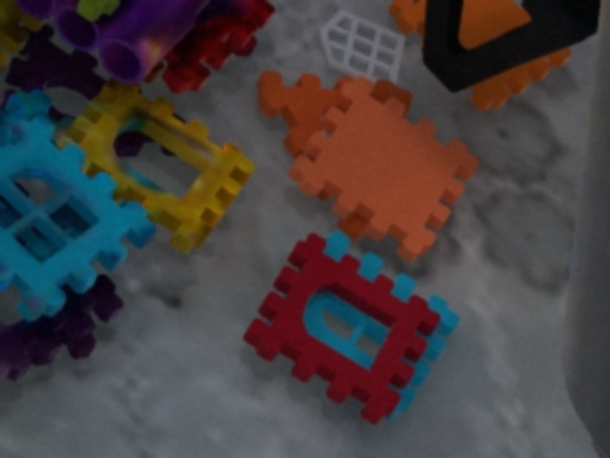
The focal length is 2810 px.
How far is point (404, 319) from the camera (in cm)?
79.5
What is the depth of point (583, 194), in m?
0.33
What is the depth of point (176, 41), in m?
0.79
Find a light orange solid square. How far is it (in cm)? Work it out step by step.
Pixel: (388, 171)
Endpoints: (320, 126), (450, 212)
Span in the image = √((450 − 320)² + (212 − 126)²) = 156 px
True span ≈ 4.6 cm
Depth = focal length × true span ÷ span in the image = 2810 × 4.6 ÷ 156 = 82.9 cm
